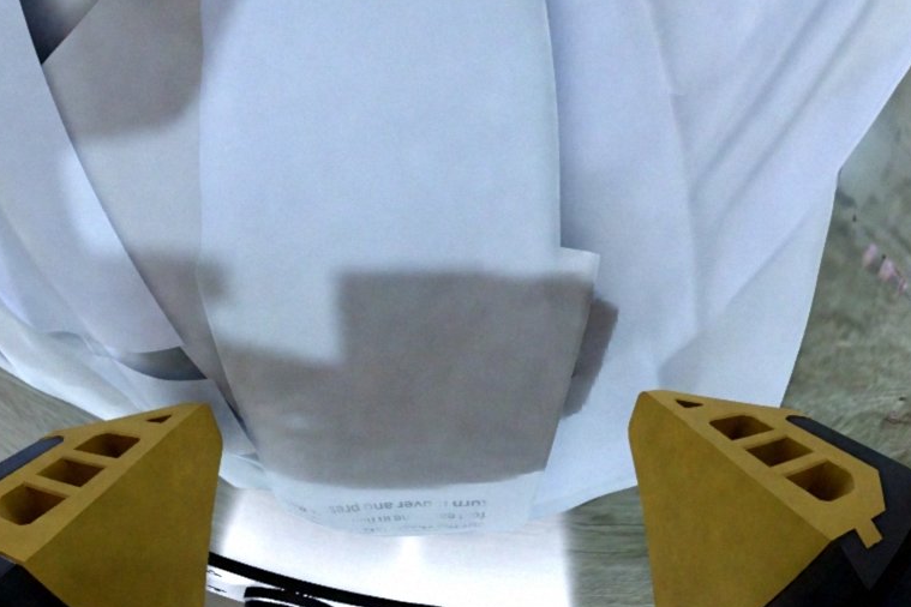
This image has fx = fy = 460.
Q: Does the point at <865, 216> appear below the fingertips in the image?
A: No.
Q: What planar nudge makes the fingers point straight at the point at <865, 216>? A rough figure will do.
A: Needs 14 centimeters right and 4 centimeters up to point at the point at <865, 216>.
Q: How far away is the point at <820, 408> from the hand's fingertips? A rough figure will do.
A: About 18 centimeters from the point at <820, 408>.
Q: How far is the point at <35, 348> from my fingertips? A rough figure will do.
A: Roughly 13 centimeters.
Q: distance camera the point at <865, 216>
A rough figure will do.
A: The point at <865, 216> sits about 9 centimeters away.
